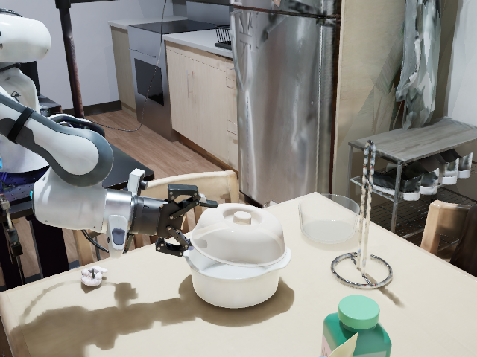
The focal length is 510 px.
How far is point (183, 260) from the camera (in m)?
1.202
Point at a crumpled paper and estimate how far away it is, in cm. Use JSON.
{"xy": [88, 282], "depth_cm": 109.2}
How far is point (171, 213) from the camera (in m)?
1.000
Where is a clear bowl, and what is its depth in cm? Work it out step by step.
Pixel: (316, 224)
Edge pixels: (299, 219), (357, 219)
Apparent span = 357 - 299 = 58 px
Actual span: about 14.1 cm
Depth = focal length * actual span / apparent span = 510 * 14.1 / 58 = 124.0 cm
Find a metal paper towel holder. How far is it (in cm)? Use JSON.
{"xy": [352, 255], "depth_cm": 119.1}
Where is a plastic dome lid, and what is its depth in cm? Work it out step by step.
Pixel: (221, 238)
Edge pixels: (195, 227), (284, 242)
Apparent span = sqrt((284 - 195)^2 + (242 - 227)^2) = 90 px
Actual span: about 18.5 cm
Depth = focal length * actual span / apparent span = 510 * 18.5 / 90 = 104.8 cm
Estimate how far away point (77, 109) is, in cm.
179.1
